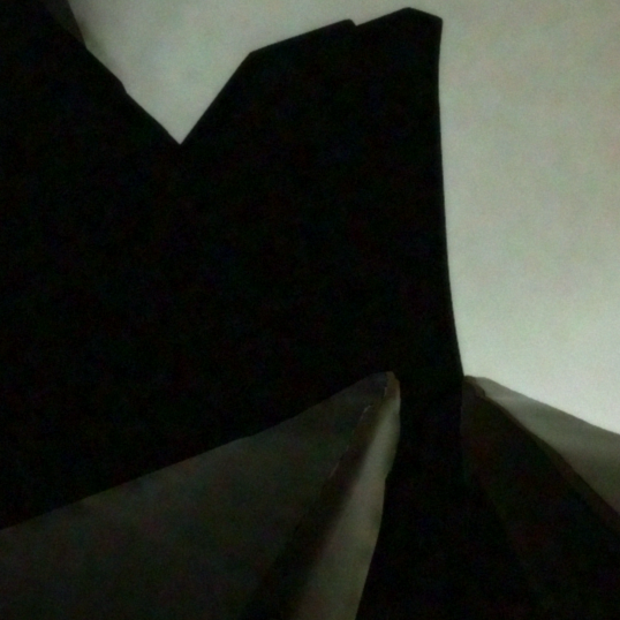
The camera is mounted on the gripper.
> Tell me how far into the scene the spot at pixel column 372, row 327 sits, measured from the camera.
~97 mm
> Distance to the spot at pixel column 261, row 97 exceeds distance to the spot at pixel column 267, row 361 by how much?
~64 mm
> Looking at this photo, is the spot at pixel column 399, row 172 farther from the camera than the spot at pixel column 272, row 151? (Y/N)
N
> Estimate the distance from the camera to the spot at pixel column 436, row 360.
~88 mm
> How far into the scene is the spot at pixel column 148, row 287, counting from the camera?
~149 mm
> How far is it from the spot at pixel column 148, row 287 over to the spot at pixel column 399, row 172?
~75 mm
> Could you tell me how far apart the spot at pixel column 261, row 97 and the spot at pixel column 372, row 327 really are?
~104 mm
